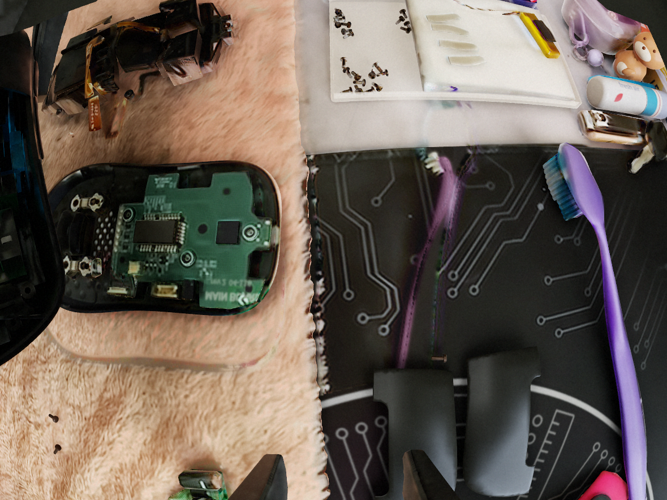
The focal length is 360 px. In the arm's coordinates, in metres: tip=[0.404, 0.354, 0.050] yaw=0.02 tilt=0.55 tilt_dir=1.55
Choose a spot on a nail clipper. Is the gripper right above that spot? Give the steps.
Nail clipper: at (615, 126)
Spot straight below the gripper: (342, 441)
Error right in the picture ≈ 0.134 m
Error up in the picture ≈ 0.127 m
Picture right, in the arm's axes = (cos(yaw), sin(yaw)) = (cos(0.02), sin(0.02)) = (1.000, 0.020)
Picture up, in the arm's axes = (-sin(yaw), cos(yaw)) = (-0.020, 1.000)
Move = error right × picture right + error up × picture up = 0.134 × (1.000, 0.020) + 0.127 × (-0.020, 1.000) = (0.131, 0.130) m
New position = tip + move = (0.404, 0.354) + (0.131, 0.130) = (0.535, 0.484) m
Length of the move = √(0.131² + 0.130²) = 0.185 m
Lined up (within 0.02 m)? 0.185 ≥ 0.02, so no
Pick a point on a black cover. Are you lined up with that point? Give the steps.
Black cover: at (510, 409)
Spot straight below the gripper: (342, 441)
Error right in the picture ≈ 0.057 m
Error up in the picture ≈ 0.009 m
Picture right, in the arm's axes = (cos(yaw), sin(yaw)) = (cos(0.02), sin(0.02)) = (1.000, 0.020)
Picture up, in the arm's axes = (-sin(yaw), cos(yaw)) = (-0.020, 1.000)
Move = error right × picture right + error up × picture up = 0.057 × (1.000, 0.020) + 0.009 × (-0.020, 1.000) = (0.057, 0.010) m
New position = tip + move = (0.404, 0.354) + (0.057, 0.010) = (0.461, 0.364) m
Length of the move = √(0.057² + 0.010²) = 0.058 m
Lined up (within 0.02 m)? 0.058 ≥ 0.02, so no
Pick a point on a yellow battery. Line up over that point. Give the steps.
Yellow battery: at (551, 52)
Spot straight below the gripper: (342, 441)
Error right in the picture ≈ 0.101 m
Error up in the picture ≈ 0.163 m
Picture right, in the arm's axes = (cos(yaw), sin(yaw)) = (cos(0.02), sin(0.02)) = (1.000, 0.020)
Picture up, in the arm's axes = (-sin(yaw), cos(yaw)) = (-0.020, 1.000)
Move = error right × picture right + error up × picture up = 0.101 × (1.000, 0.020) + 0.163 × (-0.020, 1.000) = (0.098, 0.165) m
New position = tip + move = (0.404, 0.354) + (0.098, 0.165) = (0.502, 0.519) m
Length of the move = √(0.098² + 0.165²) = 0.192 m
Already lined up (within 0.02 m)? 0.192 ≥ 0.02, so no
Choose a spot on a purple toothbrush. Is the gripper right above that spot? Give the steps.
Purple toothbrush: at (575, 176)
Spot straight below the gripper: (342, 441)
Error right in the picture ≈ 0.089 m
Error up in the picture ≈ 0.091 m
Picture right, in the arm's axes = (cos(yaw), sin(yaw)) = (cos(0.02), sin(0.02)) = (1.000, 0.020)
Picture up, in the arm's axes = (-sin(yaw), cos(yaw)) = (-0.020, 1.000)
Move = error right × picture right + error up × picture up = 0.089 × (1.000, 0.020) + 0.091 × (-0.020, 1.000) = (0.087, 0.093) m
New position = tip + move = (0.404, 0.354) + (0.087, 0.093) = (0.491, 0.447) m
Length of the move = √(0.087² + 0.093²) = 0.127 m
Lined up (within 0.02 m)? 0.127 ≥ 0.02, so no
